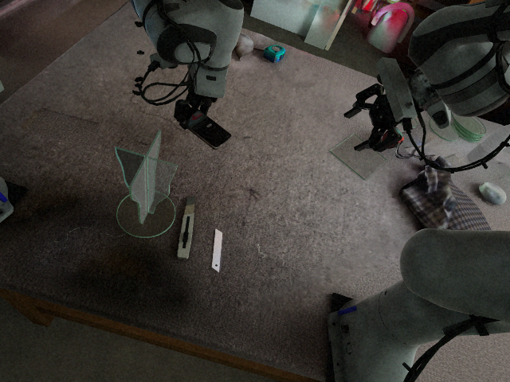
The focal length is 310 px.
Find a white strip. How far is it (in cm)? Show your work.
Location: (217, 254)
Edges: (215, 269), (218, 230)
Size in the image = sqrt((218 - 215)^2 + (269 - 230)^2) = 39 px
Physical size ≈ 9.6 cm
Depth = focal length * physical size / size in the image = 310 * 9.6 / 39 = 76.3 cm
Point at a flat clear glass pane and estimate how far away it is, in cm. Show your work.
Location: (364, 165)
Edges: (341, 142), (376, 170)
Size in the image = sqrt((376 - 341)^2 + (170 - 142)^2) = 45 px
Physical size ≈ 14.6 cm
Depth = focal length * physical size / size in the image = 310 * 14.6 / 45 = 100.6 cm
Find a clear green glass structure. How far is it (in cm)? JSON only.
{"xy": [148, 186], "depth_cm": 65.0}
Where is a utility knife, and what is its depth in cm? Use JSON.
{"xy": [185, 224], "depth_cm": 73.5}
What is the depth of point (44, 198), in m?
0.69
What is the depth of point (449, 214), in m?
0.92
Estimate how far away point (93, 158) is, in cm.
78.6
